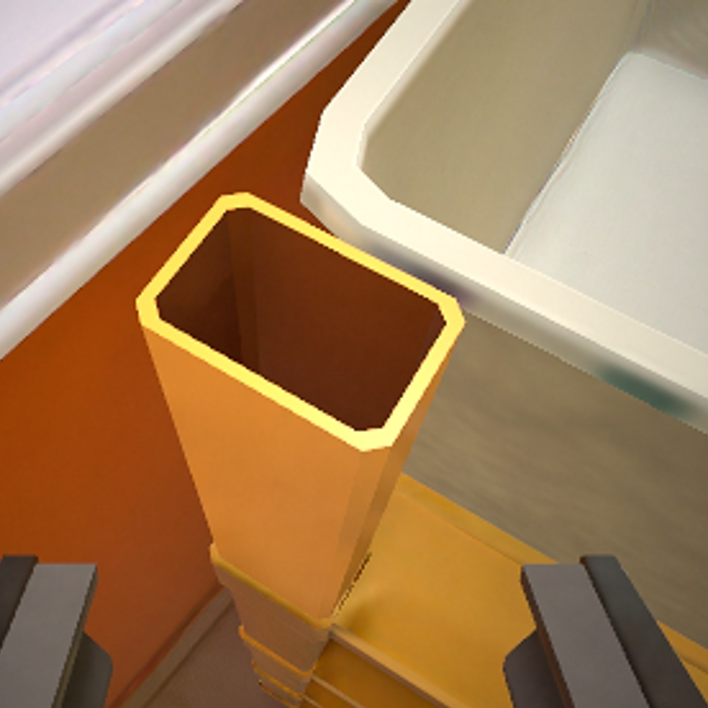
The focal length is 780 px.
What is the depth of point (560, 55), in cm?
19.8
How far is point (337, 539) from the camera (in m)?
0.118
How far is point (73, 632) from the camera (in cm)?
8.8
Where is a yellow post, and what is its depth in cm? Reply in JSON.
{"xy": [324, 383], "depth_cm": 12.7}
